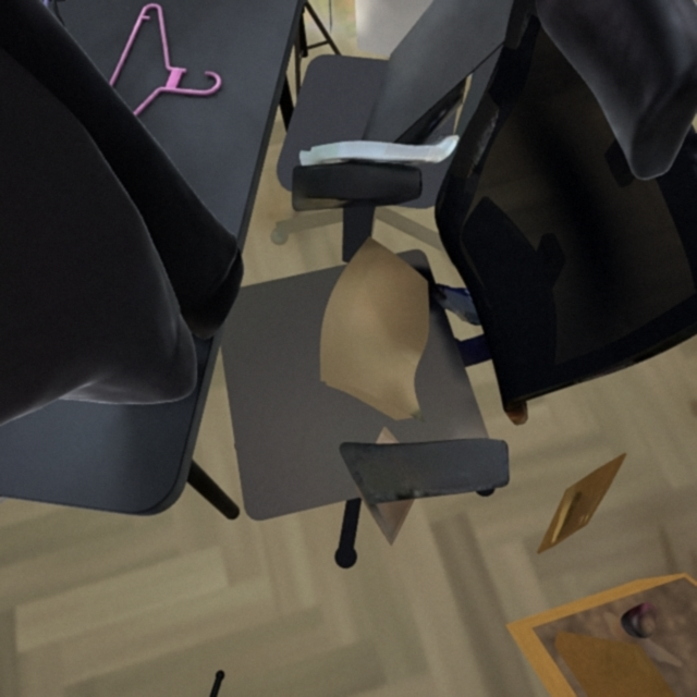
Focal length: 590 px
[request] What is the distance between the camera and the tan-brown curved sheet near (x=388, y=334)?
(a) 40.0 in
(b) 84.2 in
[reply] a
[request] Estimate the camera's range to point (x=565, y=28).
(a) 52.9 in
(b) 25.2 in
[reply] b
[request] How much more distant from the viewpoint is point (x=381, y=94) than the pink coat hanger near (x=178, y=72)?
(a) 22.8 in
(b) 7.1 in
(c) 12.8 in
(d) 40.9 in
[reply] c
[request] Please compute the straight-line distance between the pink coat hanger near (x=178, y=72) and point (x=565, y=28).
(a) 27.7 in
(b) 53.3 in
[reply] a
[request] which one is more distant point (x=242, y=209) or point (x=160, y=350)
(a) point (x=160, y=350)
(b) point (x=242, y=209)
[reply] b
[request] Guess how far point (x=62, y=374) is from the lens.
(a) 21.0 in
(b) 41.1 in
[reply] a
